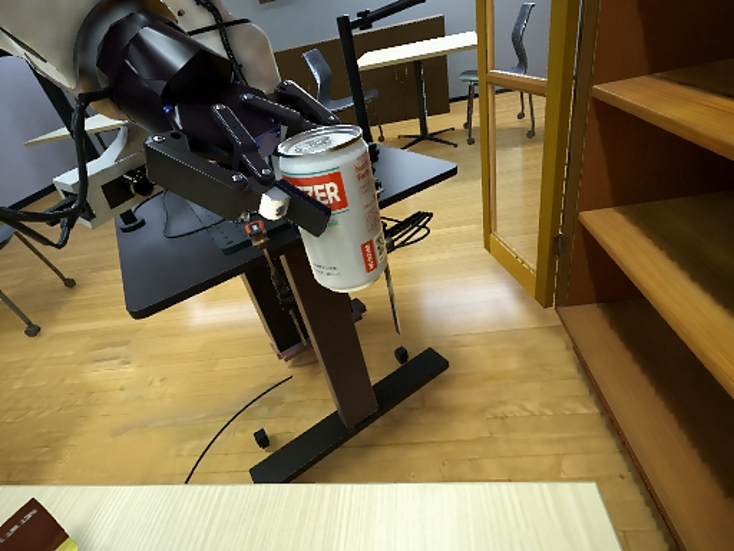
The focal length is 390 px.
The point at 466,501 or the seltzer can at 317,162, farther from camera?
the point at 466,501
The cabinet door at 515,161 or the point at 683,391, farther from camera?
the cabinet door at 515,161
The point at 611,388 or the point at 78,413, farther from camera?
the point at 78,413
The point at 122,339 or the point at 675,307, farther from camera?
the point at 122,339
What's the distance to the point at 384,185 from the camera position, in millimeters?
~712 millimetres
